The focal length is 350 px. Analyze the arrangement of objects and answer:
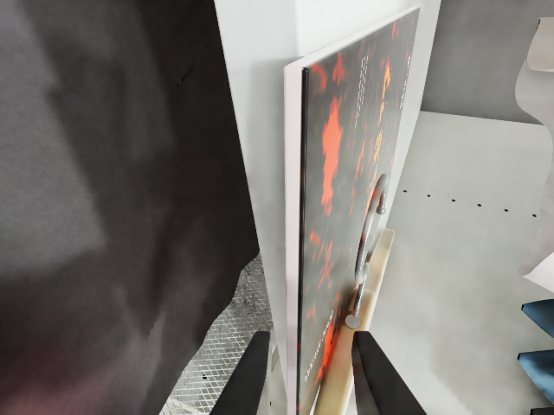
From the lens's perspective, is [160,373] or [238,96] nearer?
[238,96]

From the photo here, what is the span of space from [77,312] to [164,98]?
4.52 inches

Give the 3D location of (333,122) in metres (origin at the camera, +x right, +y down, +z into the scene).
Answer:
(0.014, -0.021, 0.085)

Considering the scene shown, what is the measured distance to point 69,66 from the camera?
0.145 meters

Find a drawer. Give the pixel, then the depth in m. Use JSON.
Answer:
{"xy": [273, 341], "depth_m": 0.327}

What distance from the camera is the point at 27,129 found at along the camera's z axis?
0.138 metres

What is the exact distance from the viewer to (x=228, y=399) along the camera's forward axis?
77mm

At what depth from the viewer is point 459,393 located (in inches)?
11.45

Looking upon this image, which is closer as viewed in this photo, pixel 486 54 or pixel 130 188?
pixel 130 188

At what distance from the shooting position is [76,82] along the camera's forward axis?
0.149 metres

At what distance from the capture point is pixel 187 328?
0.905 feet

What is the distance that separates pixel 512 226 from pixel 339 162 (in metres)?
0.423

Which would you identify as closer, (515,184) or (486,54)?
(515,184)

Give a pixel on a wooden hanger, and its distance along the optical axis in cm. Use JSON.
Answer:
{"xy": [336, 366], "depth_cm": 15.7}

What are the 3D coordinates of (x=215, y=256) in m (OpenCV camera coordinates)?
(-0.048, 0.039, 0.281)

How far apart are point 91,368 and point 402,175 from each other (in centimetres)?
45.4

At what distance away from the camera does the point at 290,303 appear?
0.096 meters

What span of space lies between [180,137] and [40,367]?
5.26 inches

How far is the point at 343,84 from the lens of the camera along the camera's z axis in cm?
8.6
